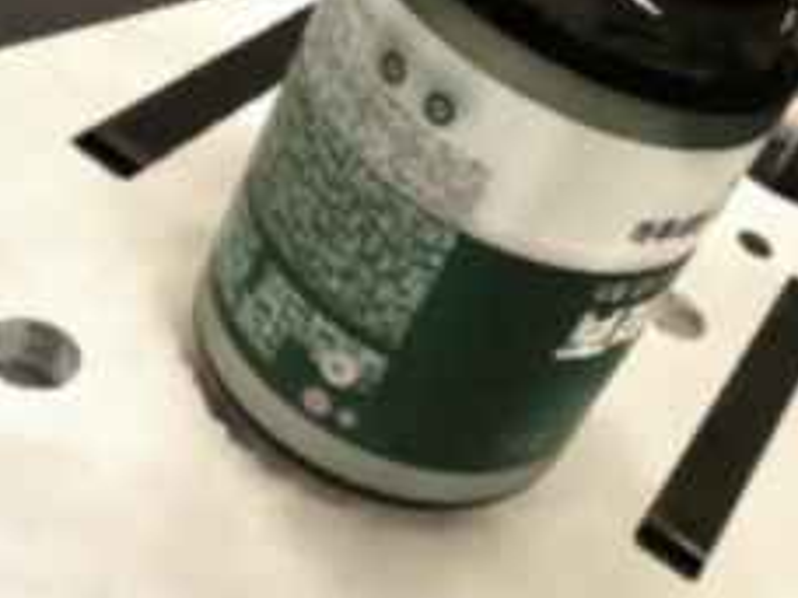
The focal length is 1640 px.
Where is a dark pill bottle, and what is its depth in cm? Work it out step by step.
Location: (407, 340)
Edges: (287, 72), (671, 285)
Size in pixels = √((671 − 287)² + (285 − 72)²) = 439 px
Physical size ≈ 5.9 cm
Depth = focal length × physical size ÷ size in pixels = 1640 × 5.9 ÷ 439 = 22.0 cm
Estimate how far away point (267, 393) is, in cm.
22.9
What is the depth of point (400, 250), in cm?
21.1
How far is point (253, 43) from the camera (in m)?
0.316
